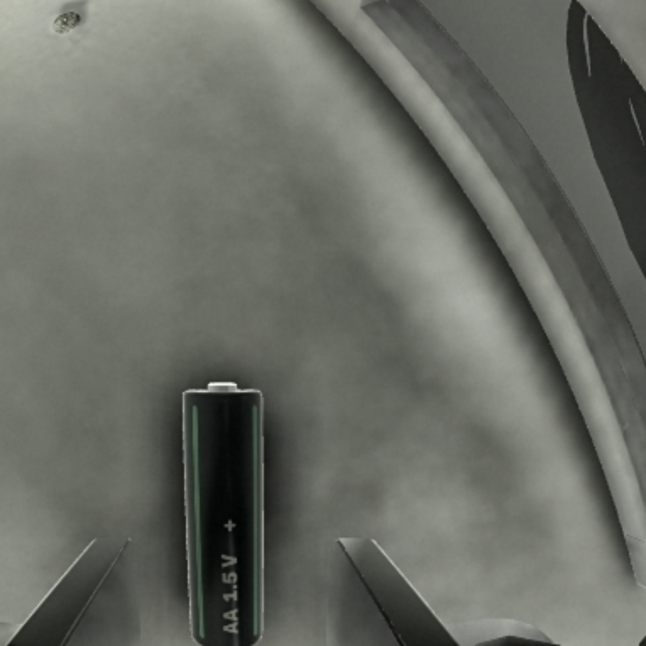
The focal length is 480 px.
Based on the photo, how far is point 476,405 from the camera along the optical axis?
0.332 feet

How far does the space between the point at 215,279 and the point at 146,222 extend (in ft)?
0.061

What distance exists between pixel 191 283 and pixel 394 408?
48 mm

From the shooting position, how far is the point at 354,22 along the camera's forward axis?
97mm

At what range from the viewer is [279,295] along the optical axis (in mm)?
95

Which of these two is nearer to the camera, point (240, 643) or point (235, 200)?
point (240, 643)

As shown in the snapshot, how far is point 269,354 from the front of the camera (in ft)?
0.306

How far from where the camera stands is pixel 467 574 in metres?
0.098

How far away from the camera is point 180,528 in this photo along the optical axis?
0.087 meters

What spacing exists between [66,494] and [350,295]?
0.071 m

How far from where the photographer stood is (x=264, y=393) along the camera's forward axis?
9.3 cm

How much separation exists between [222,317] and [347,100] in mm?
56

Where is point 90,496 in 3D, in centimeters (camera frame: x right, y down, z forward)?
(-4.5, 3.4, 8.4)

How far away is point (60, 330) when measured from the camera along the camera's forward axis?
0.281 feet

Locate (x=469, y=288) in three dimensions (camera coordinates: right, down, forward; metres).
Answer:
(0.032, -0.008, 0.103)
